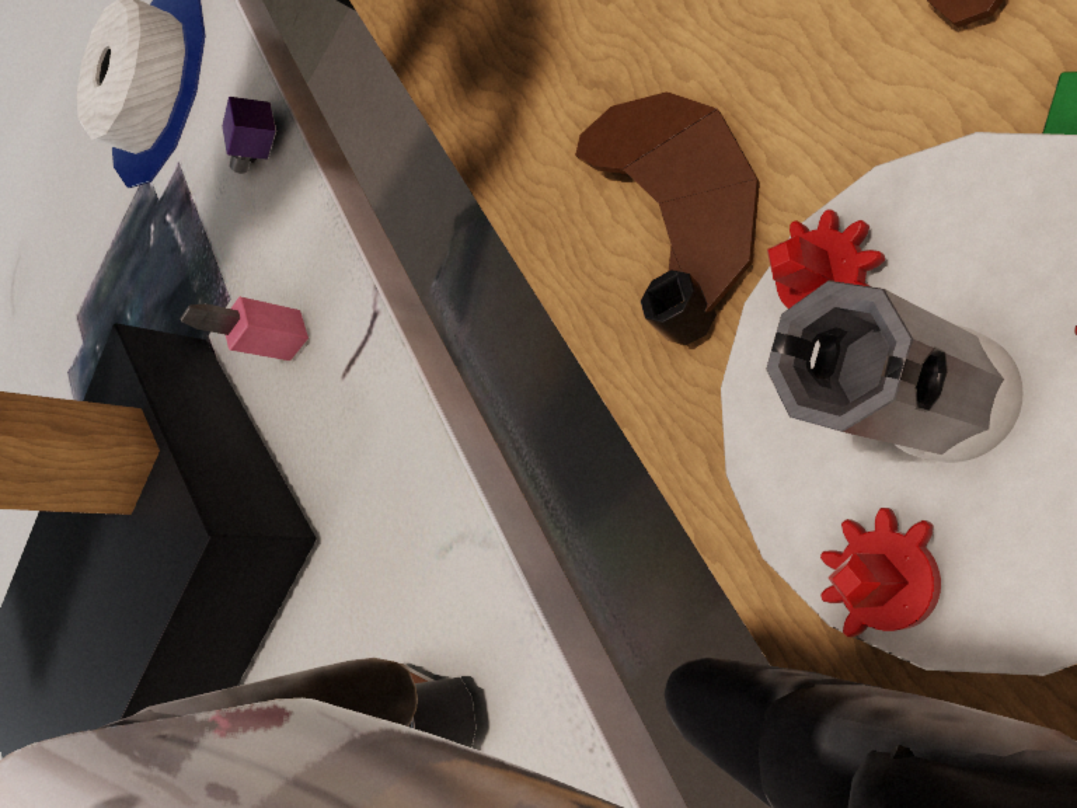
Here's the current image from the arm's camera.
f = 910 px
distance camera the white faceted ring
Measure in cm.
=> The white faceted ring appears at a camera distance of 44.5 centimeters.
Would a ruler show the purple cube-headed peg as wider than 4.4 centimeters? Reply YES or NO.
=> NO
Camera-to-purple cube-headed peg range? Measure in cm.
=> The image puts the purple cube-headed peg at a depth of 36.9 centimeters.
